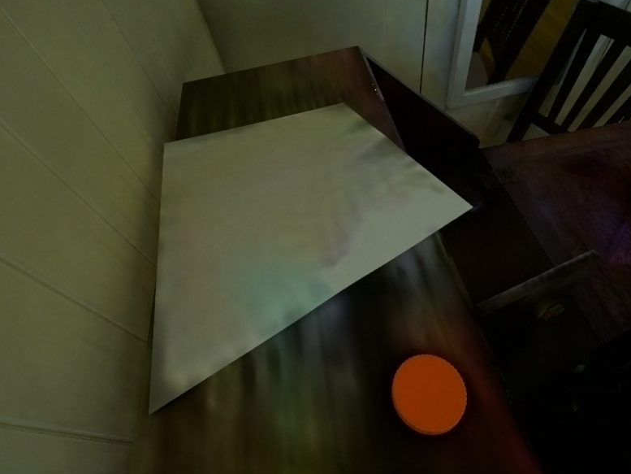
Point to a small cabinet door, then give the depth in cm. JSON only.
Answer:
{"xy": [499, 316], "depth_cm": 33.4}

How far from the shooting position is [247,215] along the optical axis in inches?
14.90

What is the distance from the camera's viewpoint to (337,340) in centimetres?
29.1

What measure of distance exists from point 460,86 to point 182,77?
85.0 centimetres

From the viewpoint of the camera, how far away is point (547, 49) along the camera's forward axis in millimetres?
1042

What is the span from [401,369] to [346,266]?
10.2 centimetres

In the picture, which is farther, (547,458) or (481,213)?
(481,213)

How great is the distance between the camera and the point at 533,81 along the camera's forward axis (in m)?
1.118

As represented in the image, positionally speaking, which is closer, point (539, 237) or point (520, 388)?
point (520, 388)

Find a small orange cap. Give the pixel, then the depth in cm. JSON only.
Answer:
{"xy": [433, 393], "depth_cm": 24.4}

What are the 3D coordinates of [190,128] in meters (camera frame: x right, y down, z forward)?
(-0.163, -0.143, 0.484)

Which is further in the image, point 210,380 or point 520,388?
point 520,388

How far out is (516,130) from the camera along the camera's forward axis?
1138 millimetres

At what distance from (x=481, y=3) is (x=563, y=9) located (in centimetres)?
25.7

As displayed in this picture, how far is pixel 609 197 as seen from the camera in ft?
2.003

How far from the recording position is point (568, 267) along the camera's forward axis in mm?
316

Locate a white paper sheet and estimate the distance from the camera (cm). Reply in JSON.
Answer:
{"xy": [246, 193], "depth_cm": 39.6}

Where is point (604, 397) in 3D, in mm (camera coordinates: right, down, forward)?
(286, 159, 341)

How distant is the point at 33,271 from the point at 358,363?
0.231 metres

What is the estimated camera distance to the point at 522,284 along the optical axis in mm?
315
